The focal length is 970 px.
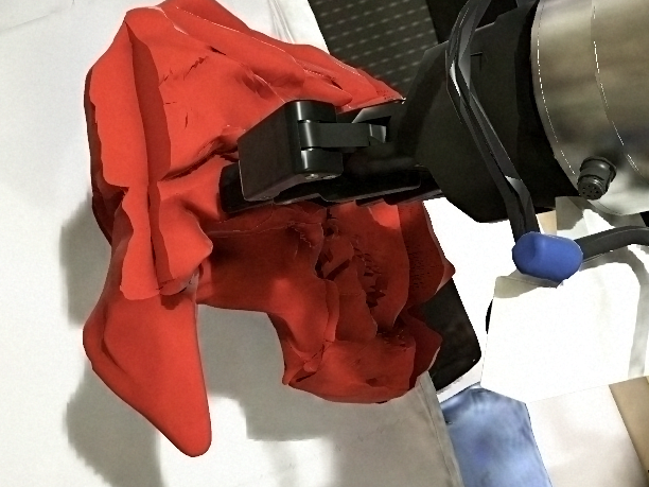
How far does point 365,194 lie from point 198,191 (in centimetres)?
9.2

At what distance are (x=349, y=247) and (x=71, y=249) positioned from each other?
0.233m

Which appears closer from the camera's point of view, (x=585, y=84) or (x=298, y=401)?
(x=585, y=84)

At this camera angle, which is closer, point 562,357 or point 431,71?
point 562,357

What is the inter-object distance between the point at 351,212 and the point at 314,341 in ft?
0.246

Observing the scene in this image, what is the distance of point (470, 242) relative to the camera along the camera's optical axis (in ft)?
4.295

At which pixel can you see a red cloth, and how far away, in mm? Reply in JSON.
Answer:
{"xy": [378, 352], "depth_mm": 546}

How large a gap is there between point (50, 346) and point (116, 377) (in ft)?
0.603

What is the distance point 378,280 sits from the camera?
557 mm

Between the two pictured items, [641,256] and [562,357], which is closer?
[562,357]

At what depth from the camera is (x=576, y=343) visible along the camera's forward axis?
311 mm

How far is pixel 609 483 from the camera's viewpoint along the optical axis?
1.279 m

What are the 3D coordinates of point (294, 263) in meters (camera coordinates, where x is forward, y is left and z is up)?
(0.477, 0.015, -0.010)

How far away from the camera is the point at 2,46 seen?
67.3 cm

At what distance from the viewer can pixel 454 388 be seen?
4.202ft

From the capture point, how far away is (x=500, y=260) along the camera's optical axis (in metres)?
1.309

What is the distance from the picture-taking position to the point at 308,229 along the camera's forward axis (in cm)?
47.1

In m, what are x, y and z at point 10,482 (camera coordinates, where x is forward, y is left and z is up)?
(0.637, 0.207, -0.157)
